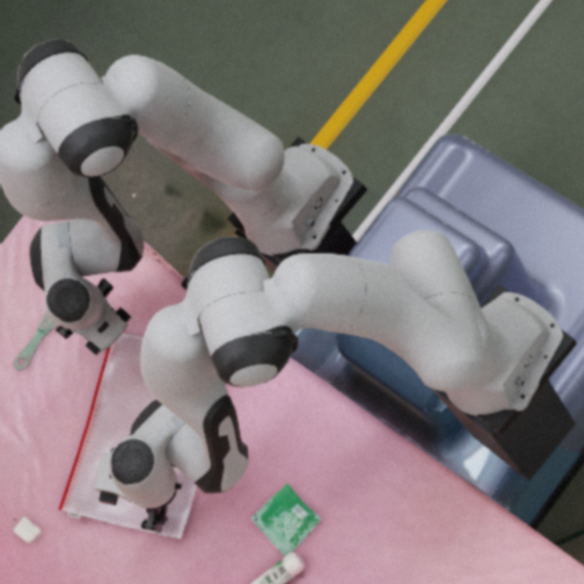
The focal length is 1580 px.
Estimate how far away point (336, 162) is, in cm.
288.7
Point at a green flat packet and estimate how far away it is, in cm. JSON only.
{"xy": [282, 524], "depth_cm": 270.1}
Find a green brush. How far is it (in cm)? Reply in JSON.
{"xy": [30, 350], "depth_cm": 294.3}
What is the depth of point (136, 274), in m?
2.946
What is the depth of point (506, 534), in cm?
260.2
